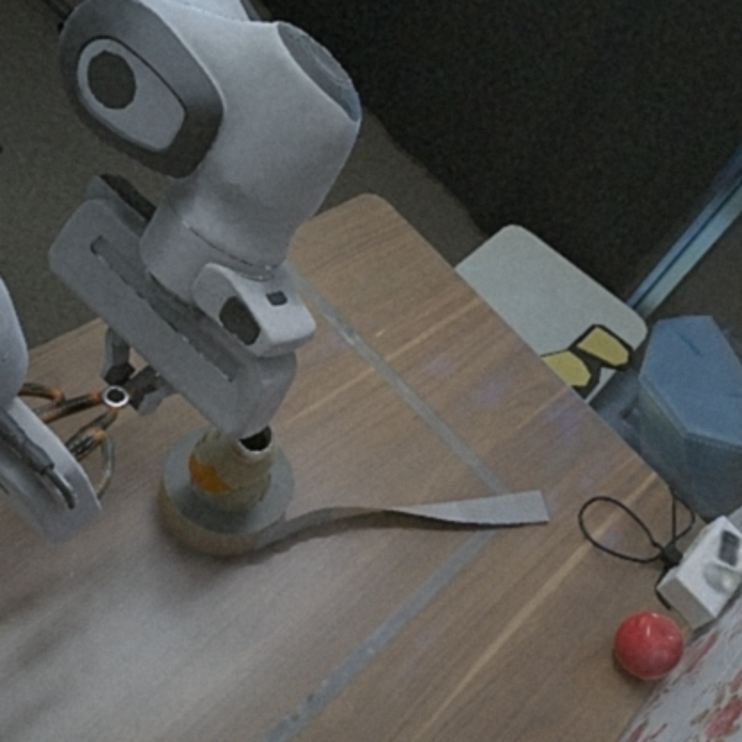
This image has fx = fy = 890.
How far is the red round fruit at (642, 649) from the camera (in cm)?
102.1
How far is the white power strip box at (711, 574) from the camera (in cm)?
110.2
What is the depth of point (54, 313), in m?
1.939
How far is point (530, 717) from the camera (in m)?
0.967
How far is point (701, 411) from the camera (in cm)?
204.1
